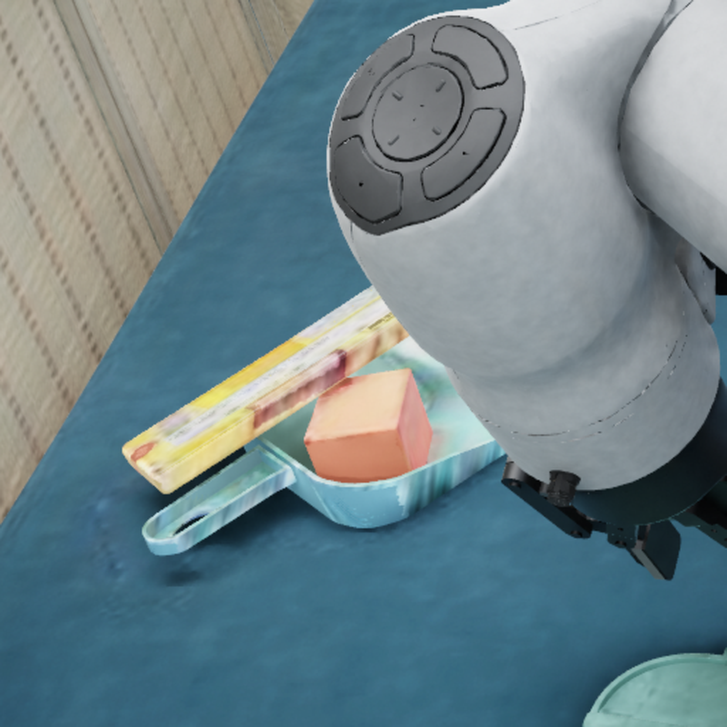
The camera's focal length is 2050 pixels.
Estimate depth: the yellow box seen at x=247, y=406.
106.4 centimeters.

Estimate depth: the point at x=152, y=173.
161.3 centimeters.

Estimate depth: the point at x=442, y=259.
61.0 centimeters.

